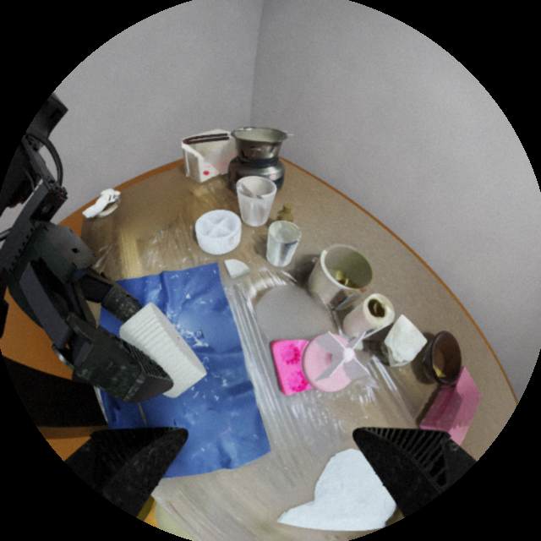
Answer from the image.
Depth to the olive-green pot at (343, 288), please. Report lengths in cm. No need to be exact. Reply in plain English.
About 27 cm.
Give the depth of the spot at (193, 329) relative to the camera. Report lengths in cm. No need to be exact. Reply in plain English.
It's 28 cm away.
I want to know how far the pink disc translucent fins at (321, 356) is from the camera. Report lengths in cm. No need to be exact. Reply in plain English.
The camera is 25 cm from the pink disc translucent fins at (321, 356).
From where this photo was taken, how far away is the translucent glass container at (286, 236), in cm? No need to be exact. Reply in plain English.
Roughly 36 cm.
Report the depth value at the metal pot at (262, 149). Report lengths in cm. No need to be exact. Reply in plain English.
The metal pot at (262, 149) sits about 38 cm away.
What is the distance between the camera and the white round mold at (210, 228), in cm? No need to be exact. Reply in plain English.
Roughly 37 cm from the viewpoint.
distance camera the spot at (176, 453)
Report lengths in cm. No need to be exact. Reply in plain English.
6 cm from the camera.
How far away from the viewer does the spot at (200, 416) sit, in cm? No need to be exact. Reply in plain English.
Approximately 20 cm.
